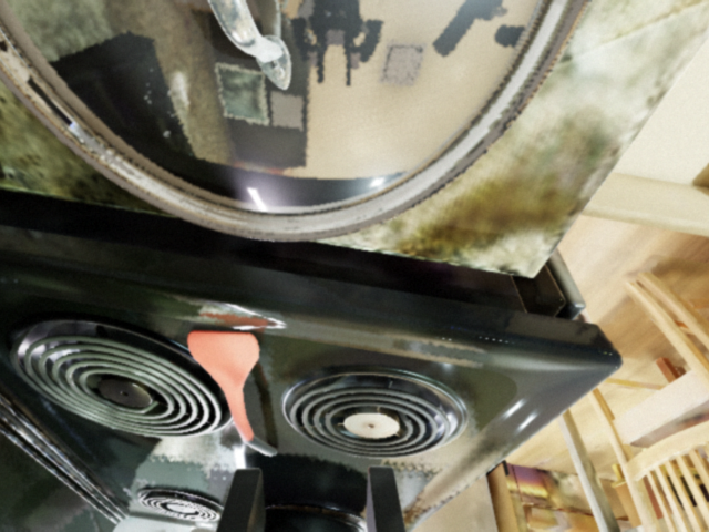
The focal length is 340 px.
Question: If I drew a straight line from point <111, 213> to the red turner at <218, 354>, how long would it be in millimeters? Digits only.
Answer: 156

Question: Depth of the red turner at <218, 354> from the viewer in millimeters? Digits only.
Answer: 255

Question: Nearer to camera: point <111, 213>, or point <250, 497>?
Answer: point <250, 497>

